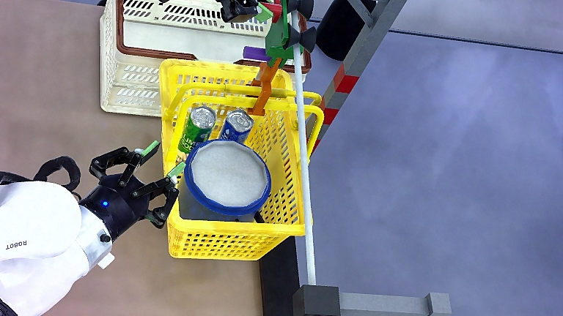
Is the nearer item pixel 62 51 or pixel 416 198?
pixel 62 51

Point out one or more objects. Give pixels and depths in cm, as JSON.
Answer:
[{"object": "saucepan lid", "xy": [234, 188], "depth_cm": 190.6}, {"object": "pin", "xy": [248, 53], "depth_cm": 168.3}]

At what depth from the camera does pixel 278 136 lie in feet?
6.565

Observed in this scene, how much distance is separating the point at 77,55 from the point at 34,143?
238 mm

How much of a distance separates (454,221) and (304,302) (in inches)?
82.42

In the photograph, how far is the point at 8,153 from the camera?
6.671ft

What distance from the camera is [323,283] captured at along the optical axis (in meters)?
3.142

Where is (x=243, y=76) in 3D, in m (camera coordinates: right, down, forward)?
(-0.072, -0.153, 2.006)

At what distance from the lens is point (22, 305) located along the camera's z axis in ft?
4.427

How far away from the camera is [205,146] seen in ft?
6.327

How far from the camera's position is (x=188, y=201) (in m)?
1.903

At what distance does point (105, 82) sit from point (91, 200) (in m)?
0.743

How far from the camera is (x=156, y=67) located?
6.678 ft

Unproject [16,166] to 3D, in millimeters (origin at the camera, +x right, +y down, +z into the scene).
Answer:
(-501, 16, 2023)

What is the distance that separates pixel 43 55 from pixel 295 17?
745 mm

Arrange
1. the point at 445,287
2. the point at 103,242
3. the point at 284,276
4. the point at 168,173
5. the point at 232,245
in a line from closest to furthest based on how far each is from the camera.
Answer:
the point at 103,242, the point at 168,173, the point at 232,245, the point at 284,276, the point at 445,287

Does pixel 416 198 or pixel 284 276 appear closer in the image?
pixel 284 276

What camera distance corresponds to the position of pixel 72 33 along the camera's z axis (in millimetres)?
2235
